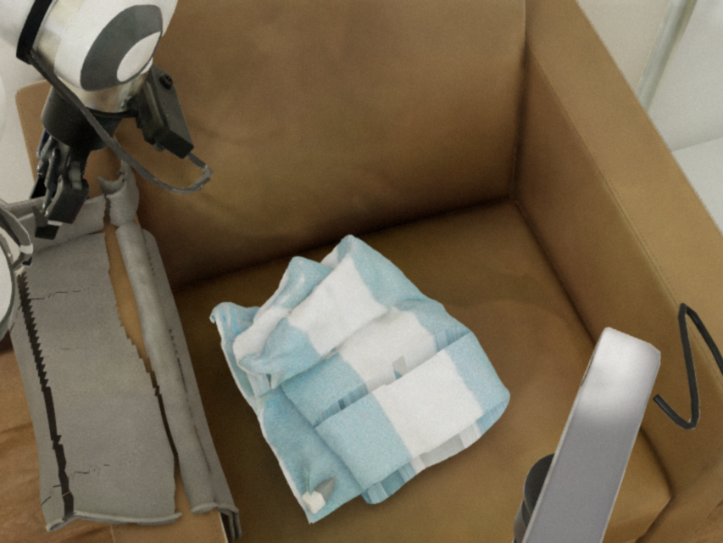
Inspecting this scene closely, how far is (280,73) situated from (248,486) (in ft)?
1.687

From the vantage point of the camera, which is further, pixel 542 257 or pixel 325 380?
pixel 542 257

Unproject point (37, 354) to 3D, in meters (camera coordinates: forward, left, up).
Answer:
(1.188, 0.358, -0.091)

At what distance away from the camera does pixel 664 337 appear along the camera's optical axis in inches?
49.74

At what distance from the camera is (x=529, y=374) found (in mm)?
1418

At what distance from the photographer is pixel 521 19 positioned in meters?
1.392

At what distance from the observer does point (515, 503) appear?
133.0 centimetres

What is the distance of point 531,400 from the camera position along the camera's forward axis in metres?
1.398

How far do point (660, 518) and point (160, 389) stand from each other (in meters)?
0.716

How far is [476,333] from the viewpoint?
1449 millimetres

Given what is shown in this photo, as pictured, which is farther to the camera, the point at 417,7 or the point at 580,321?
the point at 580,321

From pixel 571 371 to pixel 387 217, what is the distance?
1.131 ft

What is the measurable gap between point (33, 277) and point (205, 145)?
0.285m

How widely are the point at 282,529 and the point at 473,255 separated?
1.569 feet

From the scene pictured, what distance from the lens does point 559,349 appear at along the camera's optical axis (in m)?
1.445

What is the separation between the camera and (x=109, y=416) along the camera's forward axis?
1.103 metres

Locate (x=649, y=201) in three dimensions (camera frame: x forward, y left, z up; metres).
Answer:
(1.287, -0.350, 0.085)

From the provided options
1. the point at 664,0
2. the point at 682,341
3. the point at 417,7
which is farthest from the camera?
the point at 664,0

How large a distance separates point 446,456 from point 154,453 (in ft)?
1.290

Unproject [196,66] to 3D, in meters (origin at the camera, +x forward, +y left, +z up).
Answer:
(1.282, 0.198, 0.245)

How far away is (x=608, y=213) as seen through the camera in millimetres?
1320

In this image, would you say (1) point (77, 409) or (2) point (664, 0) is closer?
(1) point (77, 409)

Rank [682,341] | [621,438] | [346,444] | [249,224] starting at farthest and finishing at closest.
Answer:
[249,224] > [346,444] > [682,341] > [621,438]
